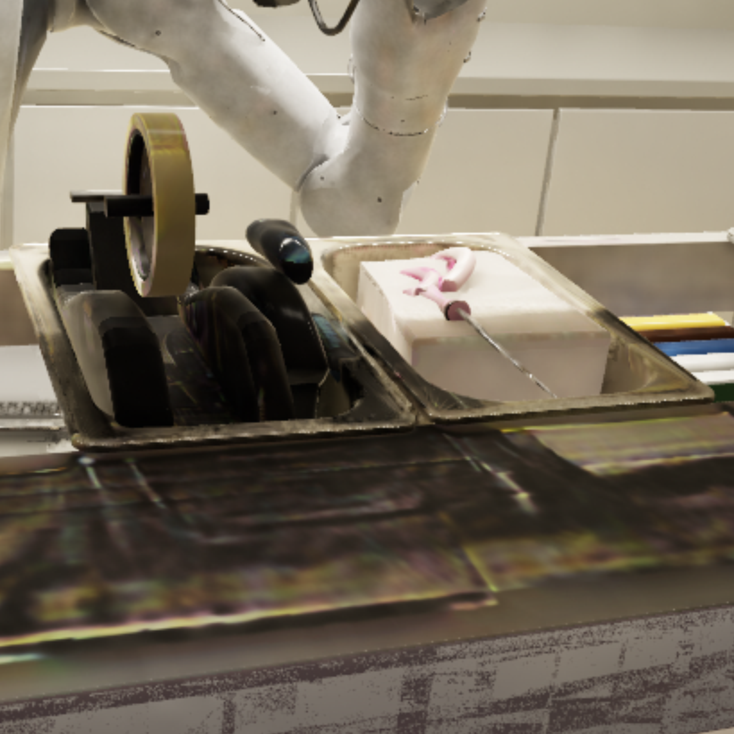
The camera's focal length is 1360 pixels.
Find the real distance, not the image one, between the steel pan at (90, 428) and the spot at pixel (4, 371). Measure in cm.
Answer:
46.7
Depth check: which is nearer the camera, the steel pan at (90, 428) or the spot at pixel (204, 11)?
Answer:
steel pan at (90, 428)
How far away does the spot at pixel (344, 154) sit from the point where this was shot? Measure in cm.
Answer:
126.0
What distance separates the spot at pixel (204, 11) from the spot at pixel (237, 63)? Measure in cm.
Answer:
5.5
Determine whether the spot at pixel (384, 162) or the spot at pixel (443, 407) is closer to the camera.
Answer:
spot at pixel (443, 407)
Say which is more distant from the camera: the spot at pixel (4, 371) or the spot at pixel (237, 63).
Answer:
spot at pixel (237, 63)
Would you say the spot at pixel (135, 190) lies more than 100 centimetres from where the camera is?
Answer:
no
Next, the distance between the spot at pixel (344, 154) and the spot at pixel (443, 407). Measure in cm.
Answer:
62.3
